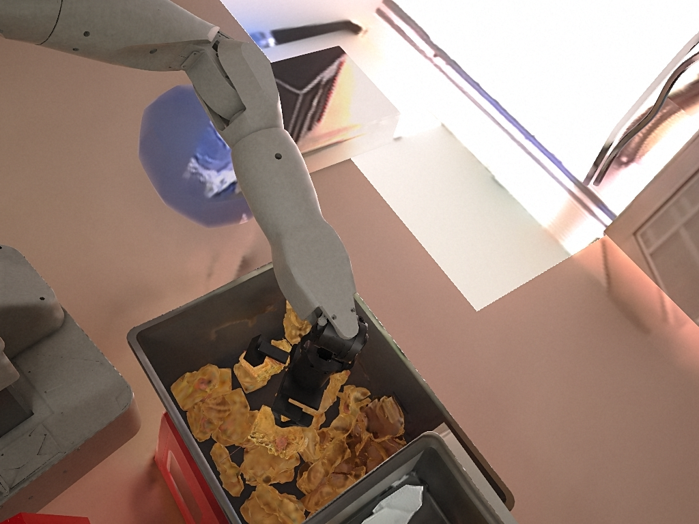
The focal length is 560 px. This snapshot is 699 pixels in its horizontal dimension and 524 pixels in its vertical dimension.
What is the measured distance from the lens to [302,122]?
6.708ft

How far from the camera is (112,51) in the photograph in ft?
2.384

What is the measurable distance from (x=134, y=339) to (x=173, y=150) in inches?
34.78

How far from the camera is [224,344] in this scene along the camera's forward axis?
116.8 centimetres

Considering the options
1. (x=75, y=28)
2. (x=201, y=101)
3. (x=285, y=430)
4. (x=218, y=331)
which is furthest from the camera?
(x=218, y=331)

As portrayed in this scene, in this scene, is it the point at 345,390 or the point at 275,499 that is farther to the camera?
the point at 345,390

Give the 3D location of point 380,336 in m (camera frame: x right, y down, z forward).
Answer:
(0.058, 0.137, 1.046)

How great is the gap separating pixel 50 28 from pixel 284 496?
83.4cm

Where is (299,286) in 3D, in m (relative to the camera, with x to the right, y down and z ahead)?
(-0.069, 0.033, 0.779)

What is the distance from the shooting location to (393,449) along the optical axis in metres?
1.066

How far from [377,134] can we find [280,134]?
1413mm

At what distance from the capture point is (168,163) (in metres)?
1.674

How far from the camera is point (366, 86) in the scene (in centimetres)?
222.9

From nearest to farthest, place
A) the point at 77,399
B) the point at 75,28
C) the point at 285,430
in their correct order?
the point at 75,28
the point at 285,430
the point at 77,399

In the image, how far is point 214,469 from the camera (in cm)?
109.3

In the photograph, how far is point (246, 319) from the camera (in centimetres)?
115.3

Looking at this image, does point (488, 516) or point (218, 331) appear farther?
point (218, 331)

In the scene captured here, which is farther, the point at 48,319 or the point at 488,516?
the point at 48,319

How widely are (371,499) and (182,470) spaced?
555mm

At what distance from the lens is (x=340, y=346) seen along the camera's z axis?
0.793 meters

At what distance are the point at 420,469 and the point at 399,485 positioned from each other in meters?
0.039

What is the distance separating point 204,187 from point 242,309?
66.6cm

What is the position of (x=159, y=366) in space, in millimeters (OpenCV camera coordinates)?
(-361, 199, 1071)
